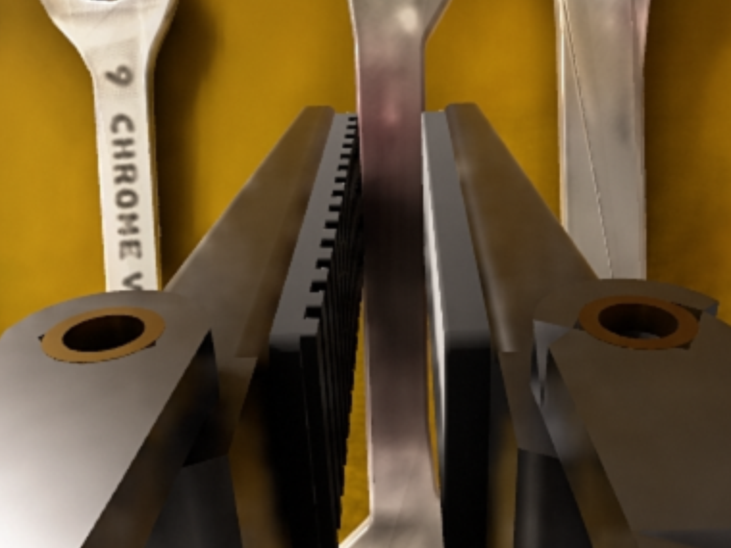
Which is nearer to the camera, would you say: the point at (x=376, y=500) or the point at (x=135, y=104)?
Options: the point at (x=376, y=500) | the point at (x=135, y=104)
the point at (x=376, y=500)
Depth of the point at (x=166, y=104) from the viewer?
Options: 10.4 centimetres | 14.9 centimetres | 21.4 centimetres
14.9 centimetres
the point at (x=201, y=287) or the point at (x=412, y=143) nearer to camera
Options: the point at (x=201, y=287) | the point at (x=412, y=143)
the point at (x=201, y=287)
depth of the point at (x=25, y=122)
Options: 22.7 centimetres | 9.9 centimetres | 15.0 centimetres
15.0 centimetres
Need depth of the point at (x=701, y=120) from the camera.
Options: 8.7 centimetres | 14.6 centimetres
14.6 centimetres
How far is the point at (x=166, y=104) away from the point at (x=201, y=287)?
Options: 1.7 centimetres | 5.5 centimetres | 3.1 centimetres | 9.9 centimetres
9.9 centimetres
